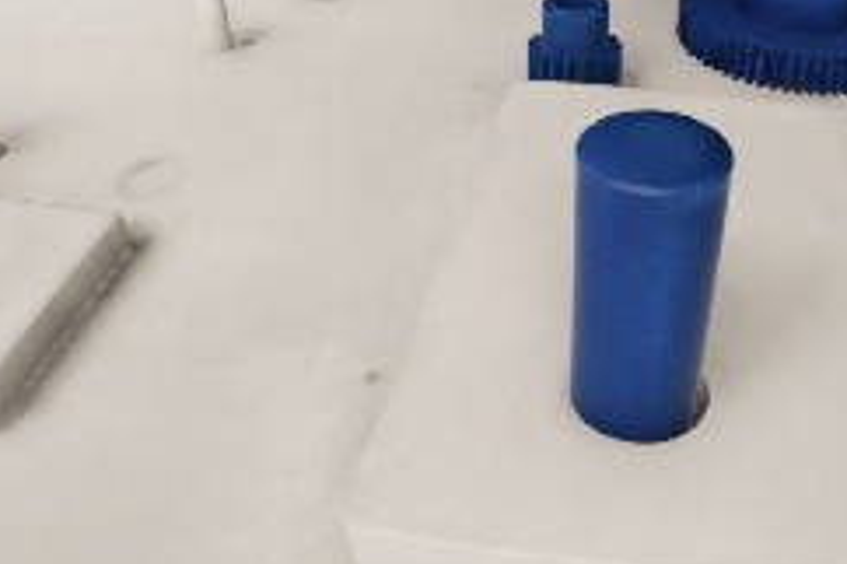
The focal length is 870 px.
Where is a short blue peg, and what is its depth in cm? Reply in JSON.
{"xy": [656, 243], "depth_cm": 8.2}
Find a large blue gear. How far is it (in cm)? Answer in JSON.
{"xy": [775, 22], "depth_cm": 20.5}
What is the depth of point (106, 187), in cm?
17.1
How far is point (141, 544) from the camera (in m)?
0.10
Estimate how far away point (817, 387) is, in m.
0.10
